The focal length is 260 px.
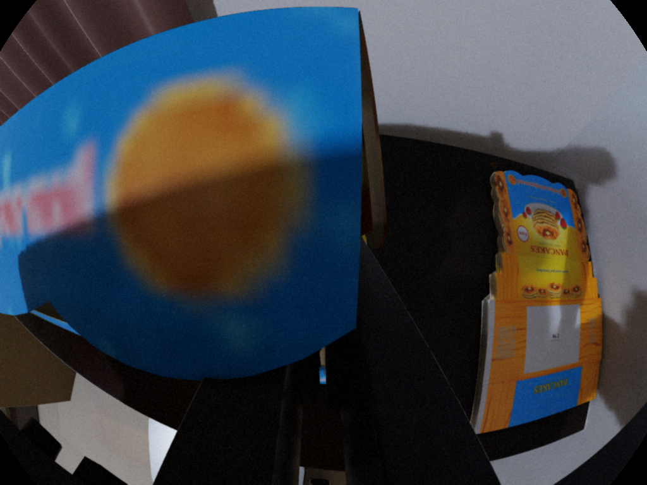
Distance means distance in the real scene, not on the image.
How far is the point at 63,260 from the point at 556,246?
0.505 meters

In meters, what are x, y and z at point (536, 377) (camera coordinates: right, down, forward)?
(0.306, 0.194, 0.245)

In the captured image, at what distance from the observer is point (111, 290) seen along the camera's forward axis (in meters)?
0.020

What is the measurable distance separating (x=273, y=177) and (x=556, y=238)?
1.609 ft

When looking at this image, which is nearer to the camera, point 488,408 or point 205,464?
point 205,464

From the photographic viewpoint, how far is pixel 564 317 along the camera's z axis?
0.268 m

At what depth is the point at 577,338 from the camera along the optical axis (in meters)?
0.253

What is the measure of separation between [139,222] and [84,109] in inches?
0.61

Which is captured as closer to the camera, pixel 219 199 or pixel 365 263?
pixel 219 199

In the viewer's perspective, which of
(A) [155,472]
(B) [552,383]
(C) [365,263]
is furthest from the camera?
(A) [155,472]

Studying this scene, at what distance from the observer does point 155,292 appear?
0.066 feet

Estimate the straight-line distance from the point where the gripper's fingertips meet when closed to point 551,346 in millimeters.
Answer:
409

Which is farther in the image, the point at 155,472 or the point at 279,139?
the point at 155,472

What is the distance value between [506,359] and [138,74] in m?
0.396

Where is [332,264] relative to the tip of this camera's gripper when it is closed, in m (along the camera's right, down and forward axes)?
(0.001, -0.007, -0.066)

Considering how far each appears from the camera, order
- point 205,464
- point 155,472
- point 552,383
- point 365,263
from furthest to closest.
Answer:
point 155,472, point 552,383, point 365,263, point 205,464

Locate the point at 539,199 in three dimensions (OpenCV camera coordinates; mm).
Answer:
(369, -74, 329)

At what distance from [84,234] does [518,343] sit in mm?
405

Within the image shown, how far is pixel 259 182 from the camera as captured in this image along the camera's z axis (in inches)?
0.72

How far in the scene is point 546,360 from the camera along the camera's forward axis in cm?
25.2

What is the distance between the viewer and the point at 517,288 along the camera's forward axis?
0.946ft

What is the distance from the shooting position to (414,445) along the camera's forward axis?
0.59 inches

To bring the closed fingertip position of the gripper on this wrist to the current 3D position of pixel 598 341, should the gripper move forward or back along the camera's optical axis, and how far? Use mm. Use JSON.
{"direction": "forward", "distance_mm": 155}

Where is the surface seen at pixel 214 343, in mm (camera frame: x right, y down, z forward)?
(-10, 9, 21)

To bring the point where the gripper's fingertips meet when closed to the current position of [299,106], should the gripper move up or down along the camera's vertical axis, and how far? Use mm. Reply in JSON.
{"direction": "up", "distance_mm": 18}

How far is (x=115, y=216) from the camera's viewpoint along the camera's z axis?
0.061ft

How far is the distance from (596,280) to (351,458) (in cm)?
54.2
